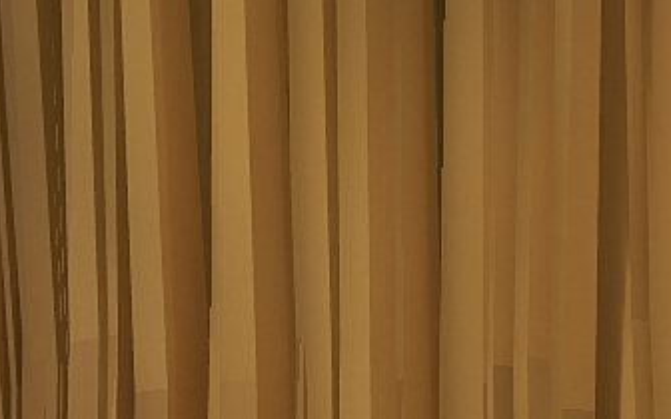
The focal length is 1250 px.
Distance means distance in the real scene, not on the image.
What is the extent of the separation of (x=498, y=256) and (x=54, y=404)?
23mm

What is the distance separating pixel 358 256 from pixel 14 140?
2.1cm

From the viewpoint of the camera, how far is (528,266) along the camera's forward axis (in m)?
0.06

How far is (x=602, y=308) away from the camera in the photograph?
0.06 m

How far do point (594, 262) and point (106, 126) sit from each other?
0.078 feet

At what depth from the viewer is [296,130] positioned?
57mm

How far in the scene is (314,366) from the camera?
2.16 inches

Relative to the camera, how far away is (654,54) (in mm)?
63

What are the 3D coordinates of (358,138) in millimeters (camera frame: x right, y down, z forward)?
(1, -3, 55)

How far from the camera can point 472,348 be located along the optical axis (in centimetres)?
5.4

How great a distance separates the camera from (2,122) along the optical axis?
0.215ft

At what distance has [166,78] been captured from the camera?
5.9cm

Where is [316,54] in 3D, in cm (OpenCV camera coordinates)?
(-0.1, -0.7, 5.7)

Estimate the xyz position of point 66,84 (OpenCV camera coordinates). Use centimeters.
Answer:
(-1.3, -0.6, 6.2)

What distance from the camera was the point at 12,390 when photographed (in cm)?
6.3
